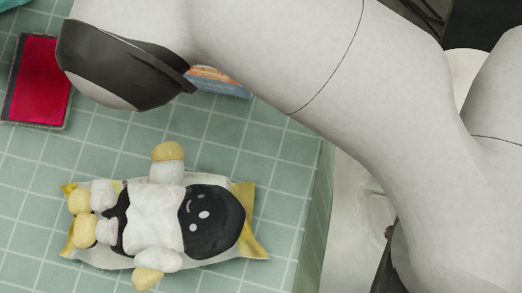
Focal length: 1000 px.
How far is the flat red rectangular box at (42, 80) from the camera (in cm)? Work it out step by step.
Actual span ~ 12.2 cm
Edges: (33, 126), (52, 34)
Span in the image = sqrt((52 - 33)**2 + (126 - 34)**2) = 94 px
Distance from the camera = focal length * actual span / span in the image = 1000 * 12.2 / 94 = 129.8 cm
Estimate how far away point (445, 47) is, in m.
1.65
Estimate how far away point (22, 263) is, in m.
1.19
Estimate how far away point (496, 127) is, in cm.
78.4
